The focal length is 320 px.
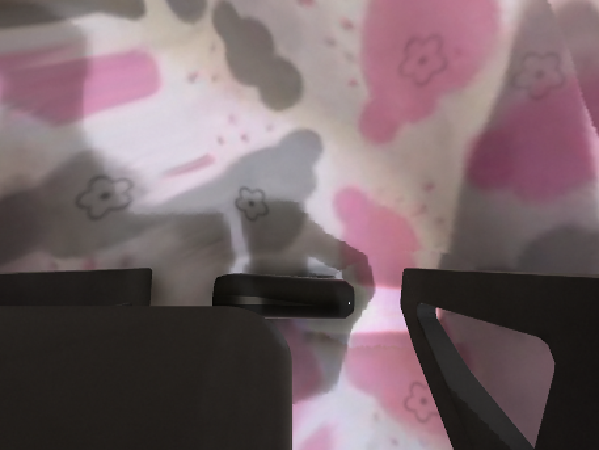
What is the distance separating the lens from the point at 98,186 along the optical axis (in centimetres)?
11.0

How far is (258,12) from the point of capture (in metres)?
0.12

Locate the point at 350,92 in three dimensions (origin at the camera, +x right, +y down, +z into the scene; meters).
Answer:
(0.020, -0.051, 0.123)

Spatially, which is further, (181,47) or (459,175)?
(181,47)

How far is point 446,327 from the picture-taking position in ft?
0.40

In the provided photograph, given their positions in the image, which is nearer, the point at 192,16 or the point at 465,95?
the point at 465,95

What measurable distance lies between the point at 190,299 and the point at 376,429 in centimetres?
8.4

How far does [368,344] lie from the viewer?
0.397 ft

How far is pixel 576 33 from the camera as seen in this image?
97 millimetres

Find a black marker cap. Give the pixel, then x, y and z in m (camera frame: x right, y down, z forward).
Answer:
[249,290], at (-0.017, 0.023, 0.111)

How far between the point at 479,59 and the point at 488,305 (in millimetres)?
81

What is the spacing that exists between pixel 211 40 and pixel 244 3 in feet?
0.08

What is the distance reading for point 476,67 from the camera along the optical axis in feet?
0.34

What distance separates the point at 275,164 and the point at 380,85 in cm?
4.9

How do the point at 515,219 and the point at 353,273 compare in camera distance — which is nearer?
the point at 515,219

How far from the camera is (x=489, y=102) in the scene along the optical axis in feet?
0.34

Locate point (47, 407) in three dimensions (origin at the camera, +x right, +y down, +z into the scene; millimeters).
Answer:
(-15, 11, 18)

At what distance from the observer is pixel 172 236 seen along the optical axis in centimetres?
11.1
